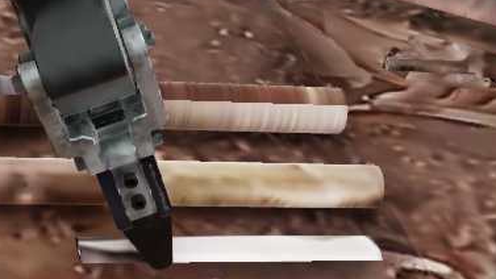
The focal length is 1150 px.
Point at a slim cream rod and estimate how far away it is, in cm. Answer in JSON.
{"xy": [198, 183], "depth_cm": 46.6}
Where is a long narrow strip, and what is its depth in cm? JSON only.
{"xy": [254, 253], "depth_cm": 43.4}
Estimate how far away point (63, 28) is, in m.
0.327
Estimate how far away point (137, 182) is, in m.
0.382
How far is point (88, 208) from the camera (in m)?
0.464
